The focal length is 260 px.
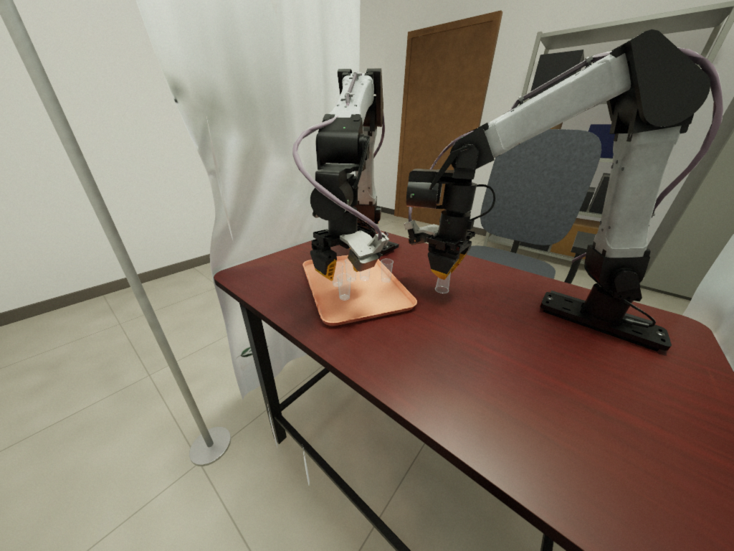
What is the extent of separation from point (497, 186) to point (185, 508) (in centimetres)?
193.3

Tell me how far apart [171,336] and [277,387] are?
0.80 meters

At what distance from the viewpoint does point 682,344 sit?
48.5cm

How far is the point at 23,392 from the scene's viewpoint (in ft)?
3.88

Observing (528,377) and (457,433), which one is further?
(528,377)

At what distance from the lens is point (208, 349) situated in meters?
1.45

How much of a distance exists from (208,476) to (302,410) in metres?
0.38

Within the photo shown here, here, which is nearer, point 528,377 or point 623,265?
point 528,377

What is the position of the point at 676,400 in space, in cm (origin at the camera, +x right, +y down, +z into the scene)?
(45.2, 18.3, 37.9)

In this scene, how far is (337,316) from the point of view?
1.745 feet

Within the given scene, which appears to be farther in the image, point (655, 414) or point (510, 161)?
point (510, 161)

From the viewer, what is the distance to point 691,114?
0.34 m

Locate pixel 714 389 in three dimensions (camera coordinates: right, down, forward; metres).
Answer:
(0.534, 0.175, 0.398)

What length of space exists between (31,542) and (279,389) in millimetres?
776

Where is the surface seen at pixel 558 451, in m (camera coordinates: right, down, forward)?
(0.231, 0.213, 0.313)

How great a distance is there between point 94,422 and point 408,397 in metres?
1.44

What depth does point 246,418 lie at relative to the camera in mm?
1101

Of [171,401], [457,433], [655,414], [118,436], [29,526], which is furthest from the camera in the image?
[171,401]

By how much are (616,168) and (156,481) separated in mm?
1512

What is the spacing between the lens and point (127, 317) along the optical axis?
5.478 feet

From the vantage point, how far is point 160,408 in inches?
44.53

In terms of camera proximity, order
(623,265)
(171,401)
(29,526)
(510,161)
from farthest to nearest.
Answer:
1. (510,161)
2. (171,401)
3. (29,526)
4. (623,265)

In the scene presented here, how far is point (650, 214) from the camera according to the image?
413 mm
